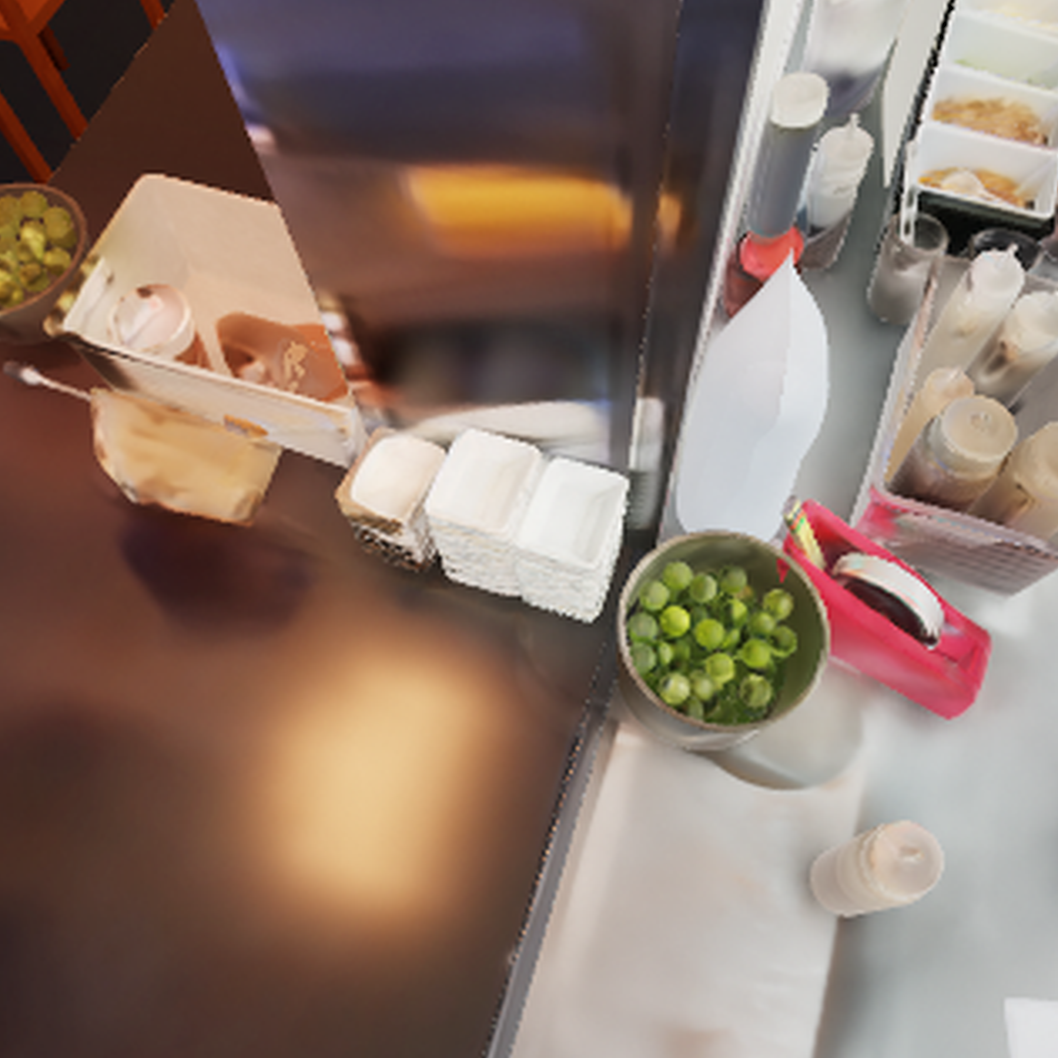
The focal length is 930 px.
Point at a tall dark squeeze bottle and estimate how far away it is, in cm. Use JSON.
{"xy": [778, 212], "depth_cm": 83.7}
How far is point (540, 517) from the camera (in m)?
0.69
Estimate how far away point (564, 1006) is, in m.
0.69
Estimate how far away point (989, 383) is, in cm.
80.8
